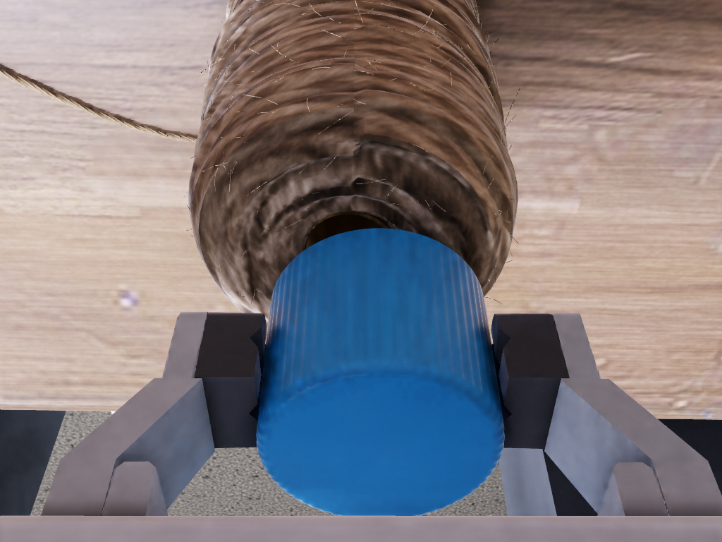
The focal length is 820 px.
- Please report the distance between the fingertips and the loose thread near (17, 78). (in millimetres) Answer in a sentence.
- I'd put it at 161 mm.
